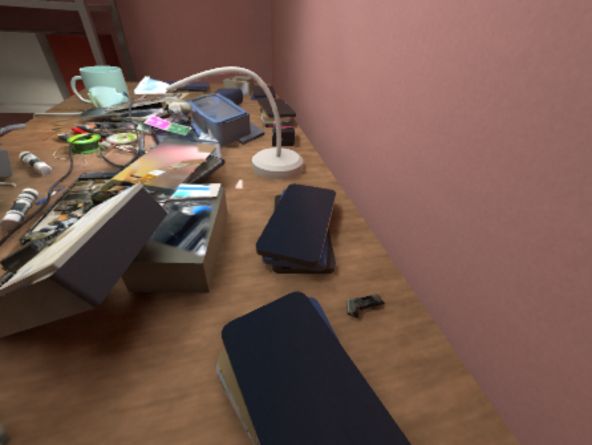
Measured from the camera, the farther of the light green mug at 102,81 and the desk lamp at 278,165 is the light green mug.
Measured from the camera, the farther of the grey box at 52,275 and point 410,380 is point 410,380.
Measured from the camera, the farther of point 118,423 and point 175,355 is point 175,355.
